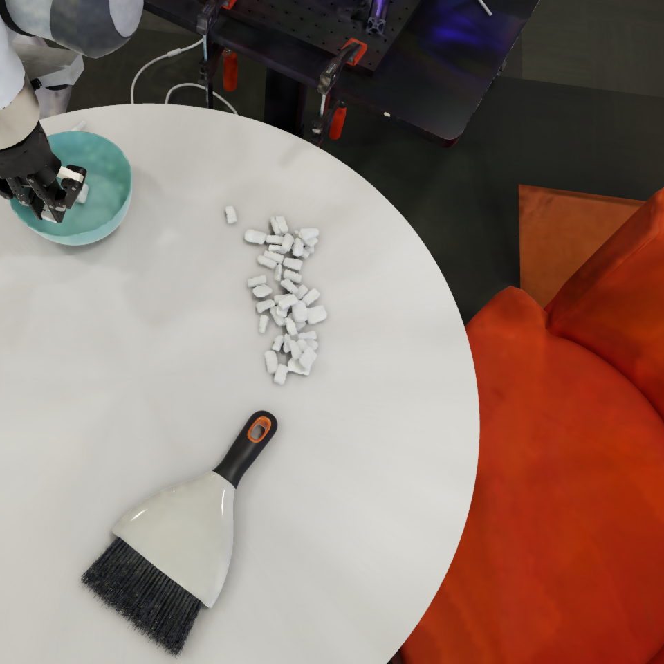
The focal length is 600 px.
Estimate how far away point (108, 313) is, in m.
0.823
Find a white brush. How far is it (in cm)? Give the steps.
Position in the image: (167, 571)
Opposite edges: (127, 621), (265, 410)
Size in pixels = √((265 − 127)² + (621 − 410)²) = 252 px
True size ≈ 28.8 cm
Distance from the camera = focal length × true size ÷ size in pixels = 600 × 28.8 ÷ 252 = 68.6 cm
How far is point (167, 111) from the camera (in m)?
0.949
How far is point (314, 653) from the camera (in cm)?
68.0
